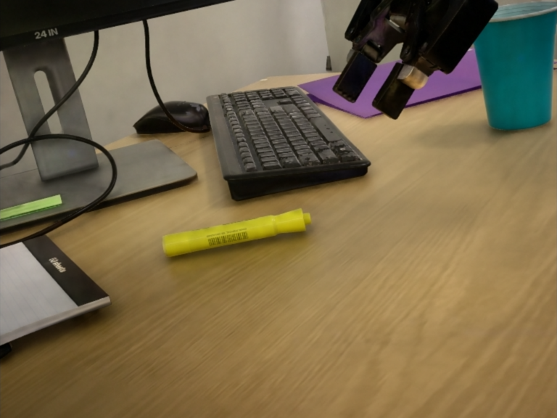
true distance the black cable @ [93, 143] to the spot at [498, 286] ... 51 centimetres
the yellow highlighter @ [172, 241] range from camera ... 61 centimetres
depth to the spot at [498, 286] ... 48 centimetres
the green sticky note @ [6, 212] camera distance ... 78 centimetres
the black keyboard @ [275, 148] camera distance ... 79 centimetres
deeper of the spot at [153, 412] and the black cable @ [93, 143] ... the black cable @ [93, 143]
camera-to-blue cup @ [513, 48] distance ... 75 centimetres
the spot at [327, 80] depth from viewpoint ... 114 centimetres
